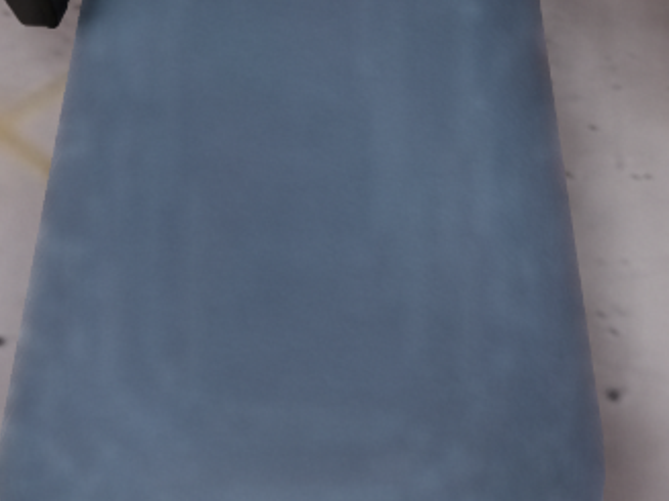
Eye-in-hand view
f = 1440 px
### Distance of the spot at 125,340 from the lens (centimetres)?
The depth is 13.6 centimetres.

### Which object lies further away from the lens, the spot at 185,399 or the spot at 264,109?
Farther: the spot at 264,109

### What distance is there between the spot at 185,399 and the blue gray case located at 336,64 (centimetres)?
Roughly 4.9 centimetres.

